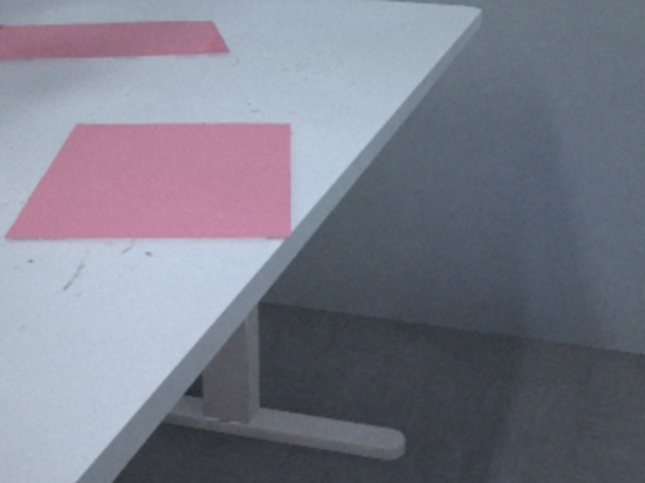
Q: What distance separates the pink paper sheet located at (190, 42) from the spot at pixel (265, 319)? In cm, please.
A: 111cm
Q: Could you figure out which of the pink paper sheet located at (190, 42) and the spot at pixel (207, 340) is farther away?
A: the pink paper sheet located at (190, 42)
Q: what depth is the spot at pixel (375, 300) at
In cm, please.
A: 242cm
